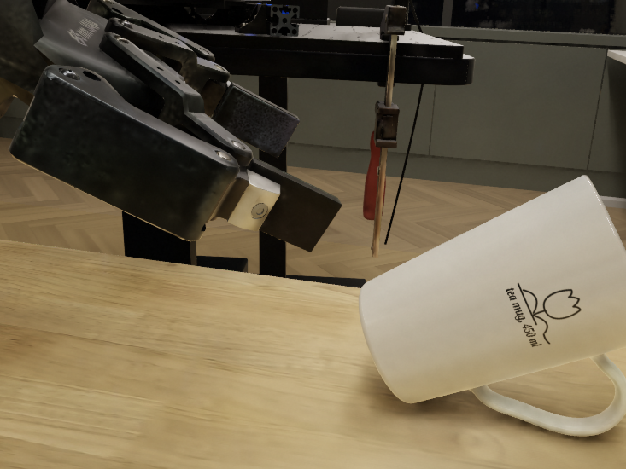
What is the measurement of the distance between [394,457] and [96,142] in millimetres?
213

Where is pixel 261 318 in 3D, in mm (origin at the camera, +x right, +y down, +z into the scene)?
(-34, 57, 465)

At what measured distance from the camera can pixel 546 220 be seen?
0.317 meters

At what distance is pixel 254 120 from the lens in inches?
12.38

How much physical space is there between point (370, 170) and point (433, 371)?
45.9cm

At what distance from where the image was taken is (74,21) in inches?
9.71

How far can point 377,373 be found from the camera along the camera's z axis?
401 mm

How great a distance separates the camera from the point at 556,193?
1.075 ft

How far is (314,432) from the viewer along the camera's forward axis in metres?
0.343

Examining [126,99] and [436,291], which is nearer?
[126,99]

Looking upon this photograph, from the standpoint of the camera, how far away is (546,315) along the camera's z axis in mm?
309

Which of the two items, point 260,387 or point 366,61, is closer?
point 260,387

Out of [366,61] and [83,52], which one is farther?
[366,61]

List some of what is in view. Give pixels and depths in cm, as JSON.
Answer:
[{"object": "white mug", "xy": [517, 288], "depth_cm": 31.2}]

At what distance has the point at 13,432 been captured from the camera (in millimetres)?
334

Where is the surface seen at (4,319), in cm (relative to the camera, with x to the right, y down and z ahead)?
(-20.0, 5.5, 44.9)

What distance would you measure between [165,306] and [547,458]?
26.6 cm
